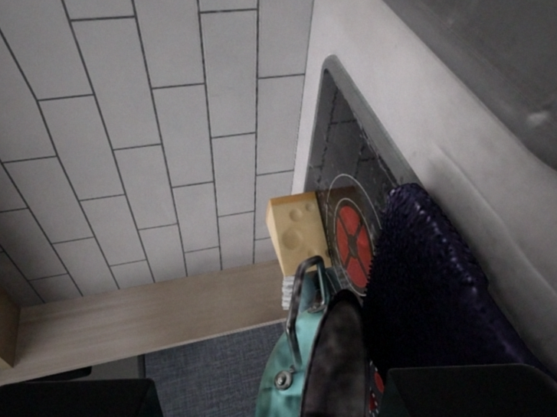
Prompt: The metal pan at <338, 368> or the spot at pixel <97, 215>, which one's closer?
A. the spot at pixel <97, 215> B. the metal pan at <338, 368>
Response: B. the metal pan at <338, 368>

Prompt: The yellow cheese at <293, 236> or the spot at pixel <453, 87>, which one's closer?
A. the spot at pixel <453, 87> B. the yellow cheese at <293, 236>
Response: A. the spot at pixel <453, 87>

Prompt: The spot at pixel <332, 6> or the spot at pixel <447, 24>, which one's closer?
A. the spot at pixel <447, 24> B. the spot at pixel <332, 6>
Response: A. the spot at pixel <447, 24>

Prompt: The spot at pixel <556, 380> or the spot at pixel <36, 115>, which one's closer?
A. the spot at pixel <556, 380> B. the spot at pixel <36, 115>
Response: A. the spot at pixel <556, 380>

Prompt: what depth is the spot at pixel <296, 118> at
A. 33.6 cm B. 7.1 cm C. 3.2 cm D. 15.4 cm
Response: A. 33.6 cm

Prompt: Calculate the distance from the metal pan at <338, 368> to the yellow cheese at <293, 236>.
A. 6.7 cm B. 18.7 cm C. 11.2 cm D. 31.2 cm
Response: C. 11.2 cm

